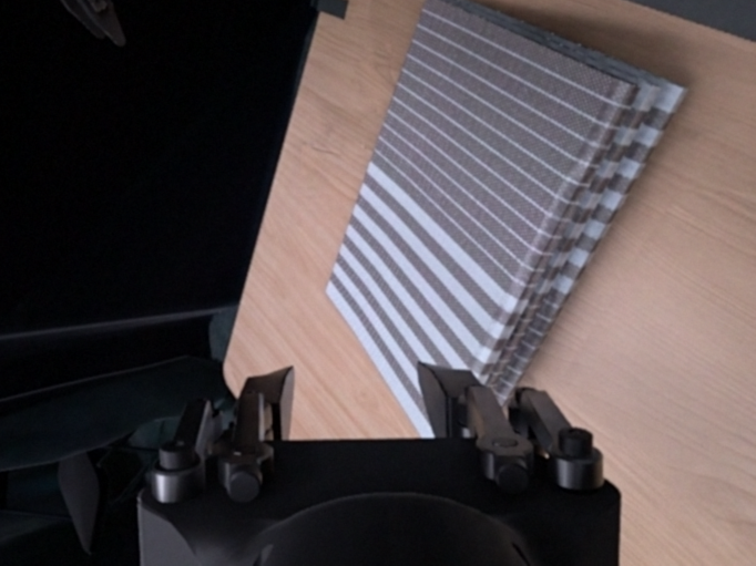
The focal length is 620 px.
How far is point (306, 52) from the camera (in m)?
1.65
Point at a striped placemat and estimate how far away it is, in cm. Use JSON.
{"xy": [506, 168], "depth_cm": 43.1}
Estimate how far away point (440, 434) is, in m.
0.19
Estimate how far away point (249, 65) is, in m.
1.60
